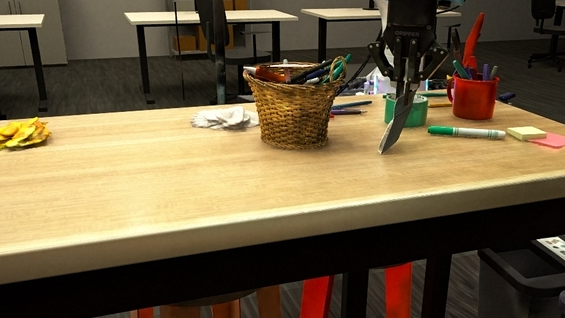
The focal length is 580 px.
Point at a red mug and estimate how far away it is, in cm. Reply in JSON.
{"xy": [474, 97], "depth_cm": 114.4}
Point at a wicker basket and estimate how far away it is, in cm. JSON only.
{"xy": [313, 127], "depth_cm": 96.2}
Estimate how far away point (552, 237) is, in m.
1.70
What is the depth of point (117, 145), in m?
0.98
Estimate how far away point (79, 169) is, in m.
0.87
